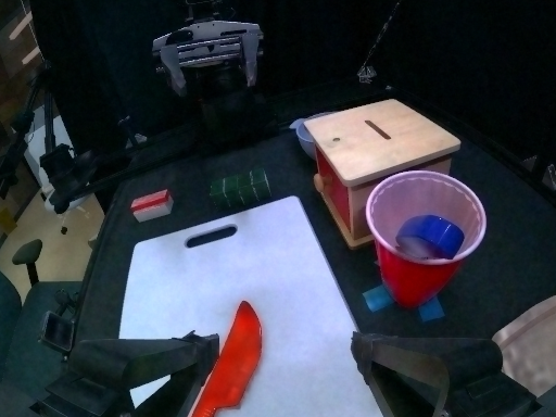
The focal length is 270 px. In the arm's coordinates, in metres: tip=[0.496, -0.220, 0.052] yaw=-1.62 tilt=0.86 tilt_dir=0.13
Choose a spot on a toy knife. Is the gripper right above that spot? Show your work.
Toy knife: pixel (239, 341)
Spot straight below the gripper: (313, 378)
Gap right in the image ≈ -0.071 m
Gap up in the image ≈ 0.041 m
Image right, in the arm's axes = (cos(yaw), sin(yaw)) = (cos(-1.62), sin(-1.62)) = (-0.049, -0.999)
Image up, in the arm's axes = (-sin(yaw), cos(yaw)) = (0.999, -0.049)
Move = gap right · image right + gap up · image up = -0.071 · (-0.049, -0.999) + 0.041 · (0.999, -0.049) = (0.044, 0.069) m
Goal = tip + move = (0.496, -0.220) + (0.044, 0.069) = (0.540, -0.151) m
Length of the move = √(0.044² + 0.069²) = 0.082 m
Lined up (within 0.02 m)? 0.082 ≥ 0.02, so no
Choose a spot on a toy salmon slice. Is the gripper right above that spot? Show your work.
Toy salmon slice: pixel (154, 199)
Spot straight below the gripper: (313, 378)
Gap right in the image ≈ -0.252 m
Gap up in the image ≈ 0.272 m
Image right, in the arm's axes = (cos(yaw), sin(yaw)) = (cos(-1.62), sin(-1.62)) = (-0.049, -0.999)
Image up, in the arm's axes = (-sin(yaw), cos(yaw)) = (0.999, -0.049)
Move = gap right · image right + gap up · image up = -0.252 · (-0.049, -0.999) + 0.272 · (0.999, -0.049) = (0.284, 0.238) m
Goal = tip + move = (0.496, -0.220) + (0.284, 0.238) = (0.780, 0.018) m
Length of the move = √(0.284² + 0.238²) = 0.371 m
Lined up (within 0.02 m)? 0.371 ≥ 0.02, so no
